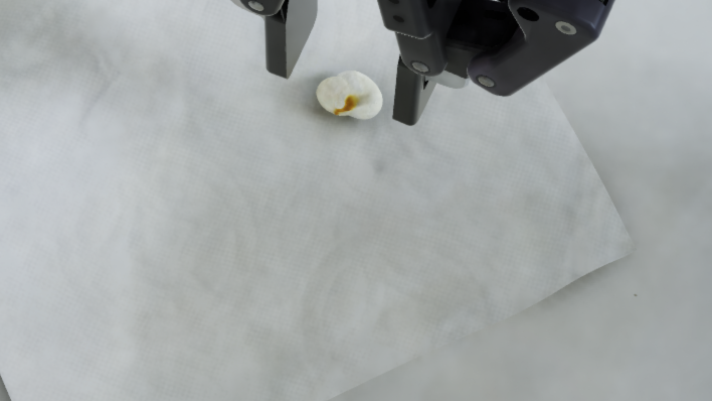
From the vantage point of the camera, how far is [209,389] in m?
0.973

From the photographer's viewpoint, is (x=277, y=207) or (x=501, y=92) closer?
(x=501, y=92)

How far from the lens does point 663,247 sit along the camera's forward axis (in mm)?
996

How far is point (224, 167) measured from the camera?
100.1 centimetres

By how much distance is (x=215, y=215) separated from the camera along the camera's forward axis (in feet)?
3.263

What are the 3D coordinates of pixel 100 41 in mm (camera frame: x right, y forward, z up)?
(-72, 1004, 45)

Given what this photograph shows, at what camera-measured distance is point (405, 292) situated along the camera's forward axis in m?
0.986

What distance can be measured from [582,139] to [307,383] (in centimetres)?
10.9

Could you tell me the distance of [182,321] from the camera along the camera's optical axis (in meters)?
0.981

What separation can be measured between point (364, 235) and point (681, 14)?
11.6 centimetres

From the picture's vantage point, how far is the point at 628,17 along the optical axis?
40.38 inches

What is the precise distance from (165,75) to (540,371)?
13.7 cm

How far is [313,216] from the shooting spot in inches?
39.16

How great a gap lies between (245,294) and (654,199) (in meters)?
0.119

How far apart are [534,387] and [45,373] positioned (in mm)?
134

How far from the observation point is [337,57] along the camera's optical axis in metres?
1.015

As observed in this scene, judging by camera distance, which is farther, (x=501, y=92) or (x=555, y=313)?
(x=555, y=313)

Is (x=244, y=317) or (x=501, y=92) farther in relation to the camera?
(x=244, y=317)

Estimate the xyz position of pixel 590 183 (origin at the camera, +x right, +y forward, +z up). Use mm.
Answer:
(66, 1000, 5)

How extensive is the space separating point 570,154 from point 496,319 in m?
0.055

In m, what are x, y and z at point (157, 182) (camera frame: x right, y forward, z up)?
(-0.056, 0.997, 0.005)
